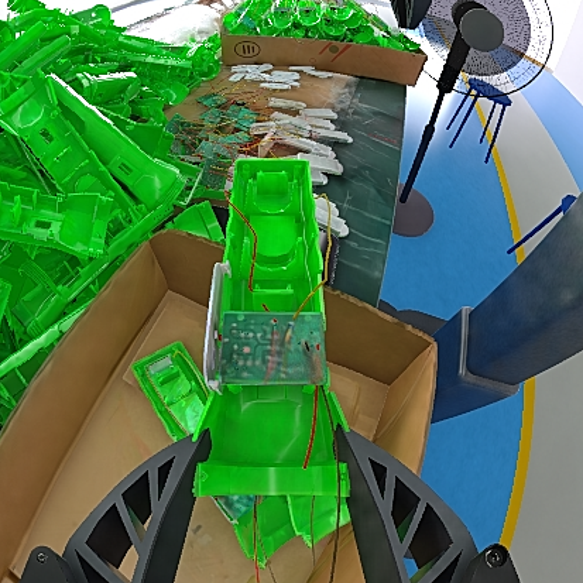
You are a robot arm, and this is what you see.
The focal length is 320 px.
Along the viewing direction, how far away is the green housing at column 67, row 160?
Around 0.199 m
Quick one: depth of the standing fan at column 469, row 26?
Around 0.518 m
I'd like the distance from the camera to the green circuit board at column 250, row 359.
Around 0.104 m
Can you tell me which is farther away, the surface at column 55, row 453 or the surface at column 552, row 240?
The surface at column 552, row 240
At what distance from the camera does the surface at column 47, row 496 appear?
Around 0.161 m
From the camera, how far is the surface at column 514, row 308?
Around 0.302 m
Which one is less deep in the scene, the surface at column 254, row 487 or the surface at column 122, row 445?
The surface at column 254, row 487
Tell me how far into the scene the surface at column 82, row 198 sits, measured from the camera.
Around 0.195 m
